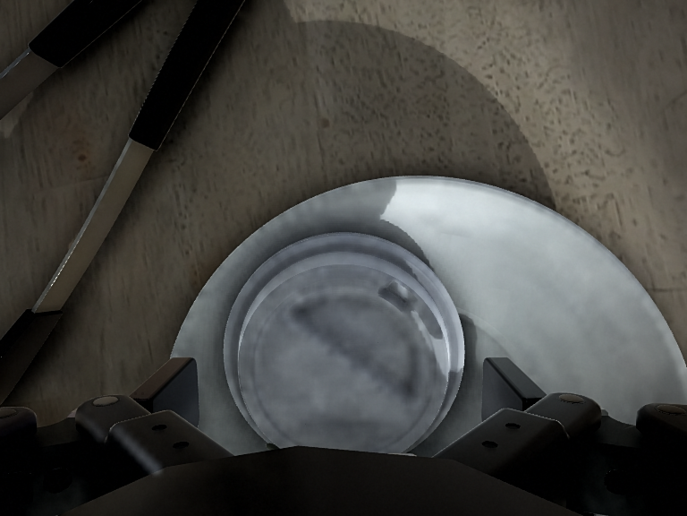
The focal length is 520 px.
Report the depth value at point column 307, row 403.
Options: 36 millimeters | 79 millimeters | 171 millimeters
171 millimeters
how far away is point column 606, row 485 from the camera in this shot
Options: 107 millimeters | 182 millimeters | 63 millimeters | 308 millimeters
107 millimeters
Tell me how far into the scene point column 310, row 333 sits, measured from the camera.
Options: 169 millimeters | 100 millimeters
169 millimeters
